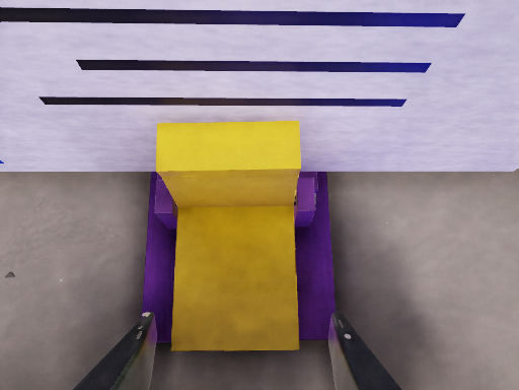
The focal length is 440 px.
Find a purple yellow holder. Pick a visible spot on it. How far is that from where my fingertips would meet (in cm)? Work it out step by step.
Where the fingertips would meet: at (241, 325), depth ≈ 14.2 cm
Purple yellow holder: at (216, 237), depth ≈ 14.8 cm
Forward = object depth - fingertip depth = 14.8 - 14.2 = 0.6 cm
Right of the fingertips ≈ -0.9 cm
Down from the fingertips ≈ -2.8 cm
Distance = √(forward² + right² + down²) = √(0.6² + (-0.9)² + (-2.8)²) = 3.0 cm
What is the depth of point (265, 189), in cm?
13.7
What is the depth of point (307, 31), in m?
0.09
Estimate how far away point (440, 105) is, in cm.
11.9
